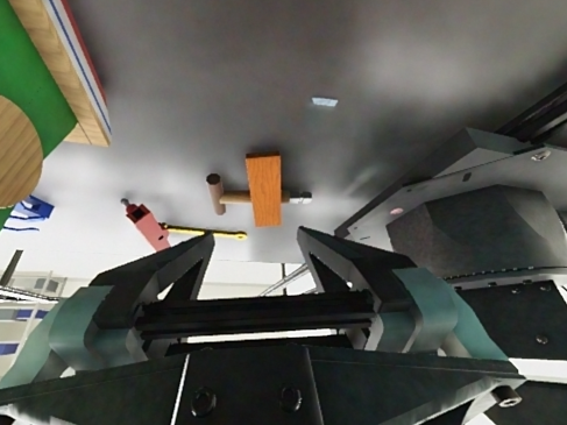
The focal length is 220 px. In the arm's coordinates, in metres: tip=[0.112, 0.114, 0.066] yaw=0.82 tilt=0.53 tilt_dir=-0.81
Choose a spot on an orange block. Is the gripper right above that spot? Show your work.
Orange block: at (267, 200)
Where the gripper would land: (255, 149)
Error right in the picture ≈ 0.011 m
Error up in the picture ≈ -0.046 m
Picture right, in the arm's axes = (cos(yaw), sin(yaw)) = (cos(0.82), sin(0.82)) = (0.682, 0.731)
Picture up, in the arm's axes = (-sin(yaw), cos(yaw)) = (-0.731, 0.682)
Move = error right · picture right + error up · picture up = 0.011 · (0.682, 0.731) + (-0.046) · (-0.731, 0.682) = (0.041, -0.023) m
Goal = tip + move = (0.112, 0.114) + (0.041, -0.023) = (0.153, 0.091) m
Length of the move = √(0.041² + (-0.023)²) = 0.047 m
Lined up (within 0.02 m)? 0.047 ≥ 0.02, so no
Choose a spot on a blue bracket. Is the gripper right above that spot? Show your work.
Blue bracket: at (42, 205)
Where the gripper would land: (255, 149)
Error right in the picture ≈ -0.258 m
Error up in the picture ≈ -0.077 m
Picture right, in the arm's axes = (cos(yaw), sin(yaw)) = (cos(0.82), sin(0.82)) = (0.682, 0.731)
Picture up, in the arm's axes = (-sin(yaw), cos(yaw)) = (-0.731, 0.682)
Move = error right · picture right + error up · picture up = -0.258 · (0.682, 0.731) + (-0.077) · (-0.731, 0.682) = (-0.120, -0.241) m
Goal = tip + move = (0.112, 0.114) + (-0.120, -0.241) = (-0.008, -0.127) m
Length of the move = √((-0.120)² + (-0.241)²) = 0.269 m
Lined up (within 0.02 m)? 0.269 ≥ 0.02, so no
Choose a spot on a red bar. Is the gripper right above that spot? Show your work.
Red bar: at (156, 231)
Where the gripper would land: (255, 149)
Error right in the picture ≈ -0.130 m
Error up in the picture ≈ -0.110 m
Picture right, in the arm's axes = (cos(yaw), sin(yaw)) = (cos(0.82), sin(0.82)) = (0.682, 0.731)
Picture up, in the arm's axes = (-sin(yaw), cos(yaw)) = (-0.731, 0.682)
Move = error right · picture right + error up · picture up = -0.130 · (0.682, 0.731) + (-0.110) · (-0.731, 0.682) = (-0.008, -0.170) m
Goal = tip + move = (0.112, 0.114) + (-0.008, -0.170) = (0.104, -0.056) m
Length of the move = √((-0.008)² + (-0.170)²) = 0.170 m
Lined up (within 0.02 m)? 0.170 ≥ 0.02, so no
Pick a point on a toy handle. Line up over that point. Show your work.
Toy handle: at (236, 196)
Where the gripper would land: (255, 149)
Error right in the picture ≈ -0.022 m
Error up in the picture ≈ -0.059 m
Picture right, in the arm's axes = (cos(yaw), sin(yaw)) = (cos(0.82), sin(0.82)) = (0.682, 0.731)
Picture up, in the arm's axes = (-sin(yaw), cos(yaw)) = (-0.731, 0.682)
Move = error right · picture right + error up · picture up = -0.022 · (0.682, 0.731) + (-0.059) · (-0.731, 0.682) = (0.028, -0.056) m
Goal = tip + move = (0.112, 0.114) + (0.028, -0.056) = (0.140, 0.058) m
Length of the move = √(0.028² + (-0.056)²) = 0.063 m
Lined up before the move (within 0.02 m)? 0.063 ≥ 0.02, so no
